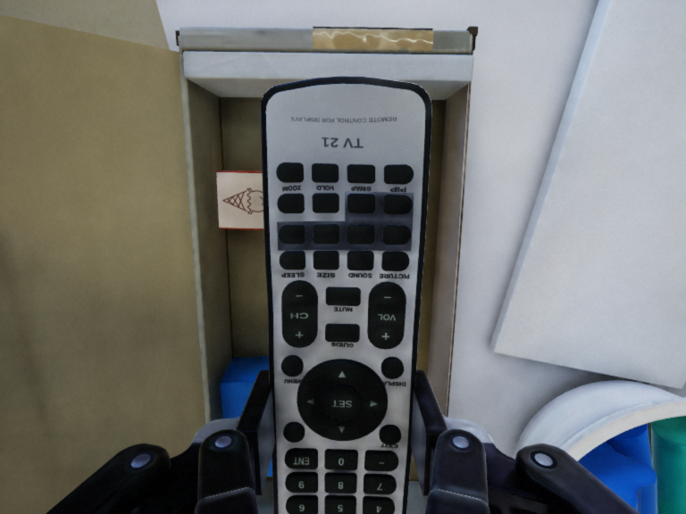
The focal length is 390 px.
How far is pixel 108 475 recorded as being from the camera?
9.0cm

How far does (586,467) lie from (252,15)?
0.28 meters

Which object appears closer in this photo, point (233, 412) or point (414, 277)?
point (414, 277)

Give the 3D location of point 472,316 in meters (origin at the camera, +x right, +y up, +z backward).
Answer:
(0.076, -0.035, -0.229)

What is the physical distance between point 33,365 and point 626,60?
28.3 cm

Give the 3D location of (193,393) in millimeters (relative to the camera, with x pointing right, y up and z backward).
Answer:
(-72, -65, -186)

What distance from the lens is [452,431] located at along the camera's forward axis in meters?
0.10

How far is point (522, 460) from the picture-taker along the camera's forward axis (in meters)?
0.09

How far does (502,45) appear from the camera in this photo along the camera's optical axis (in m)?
0.20

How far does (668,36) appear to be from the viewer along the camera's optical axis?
183 millimetres

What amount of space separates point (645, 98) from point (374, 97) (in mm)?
164

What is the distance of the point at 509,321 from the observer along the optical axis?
0.22 metres

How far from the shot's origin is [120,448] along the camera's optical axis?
0.539 ft

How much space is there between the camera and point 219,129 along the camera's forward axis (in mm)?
202

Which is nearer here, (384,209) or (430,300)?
(384,209)

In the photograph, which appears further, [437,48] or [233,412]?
[233,412]

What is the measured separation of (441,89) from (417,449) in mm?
146

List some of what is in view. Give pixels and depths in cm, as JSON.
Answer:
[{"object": "black silver remote", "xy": [347, 315], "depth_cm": 12.4}]
